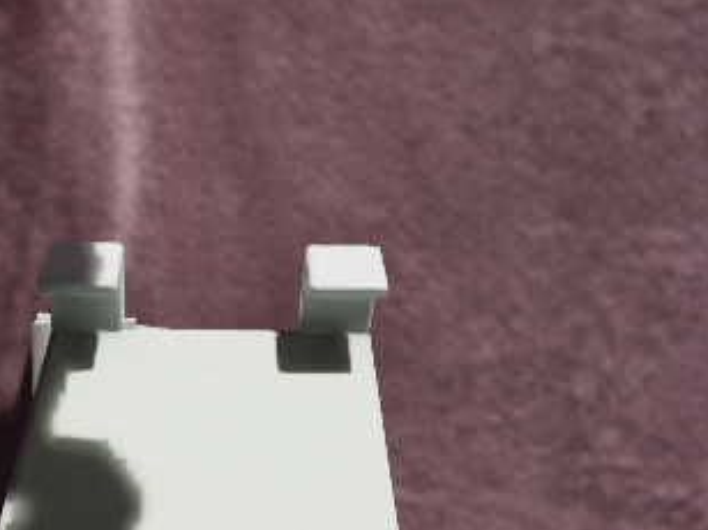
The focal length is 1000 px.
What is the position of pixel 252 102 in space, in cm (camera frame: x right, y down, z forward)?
(-2.1, -3.4, 20.6)

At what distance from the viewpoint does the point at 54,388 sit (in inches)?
6.75

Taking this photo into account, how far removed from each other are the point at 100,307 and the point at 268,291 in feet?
0.133

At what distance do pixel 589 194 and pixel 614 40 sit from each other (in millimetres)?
31

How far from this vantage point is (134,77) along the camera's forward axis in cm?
20.2

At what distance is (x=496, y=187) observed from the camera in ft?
0.699

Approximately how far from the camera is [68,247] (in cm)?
17.6

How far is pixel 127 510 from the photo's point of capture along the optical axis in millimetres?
150

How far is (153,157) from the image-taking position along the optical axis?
0.204 meters

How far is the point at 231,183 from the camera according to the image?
208mm

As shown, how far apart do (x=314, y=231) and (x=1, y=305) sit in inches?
2.67

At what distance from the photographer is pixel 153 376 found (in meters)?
0.178

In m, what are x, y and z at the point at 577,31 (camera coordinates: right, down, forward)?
(0.044, -0.047, 0.211)

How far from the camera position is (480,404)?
0.715 feet

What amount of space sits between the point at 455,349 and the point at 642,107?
0.202 ft

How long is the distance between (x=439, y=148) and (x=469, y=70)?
0.66 inches

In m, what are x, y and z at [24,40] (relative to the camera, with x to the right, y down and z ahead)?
(-0.067, -0.046, 0.197)
